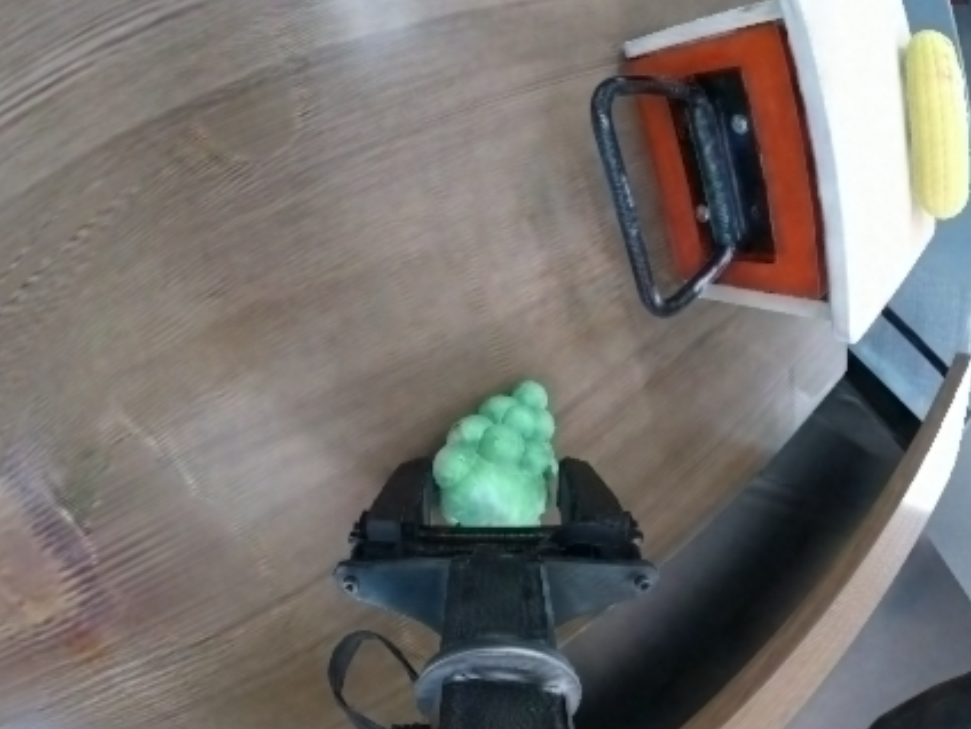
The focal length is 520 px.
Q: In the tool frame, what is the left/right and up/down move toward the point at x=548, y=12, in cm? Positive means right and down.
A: [2.4, -20.0]
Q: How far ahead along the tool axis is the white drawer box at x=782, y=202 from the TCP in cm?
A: 0.6
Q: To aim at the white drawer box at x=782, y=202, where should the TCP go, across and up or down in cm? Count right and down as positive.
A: [11.9, -11.6]
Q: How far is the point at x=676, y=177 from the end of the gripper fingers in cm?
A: 16.4
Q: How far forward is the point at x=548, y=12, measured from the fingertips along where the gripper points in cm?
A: 3.8
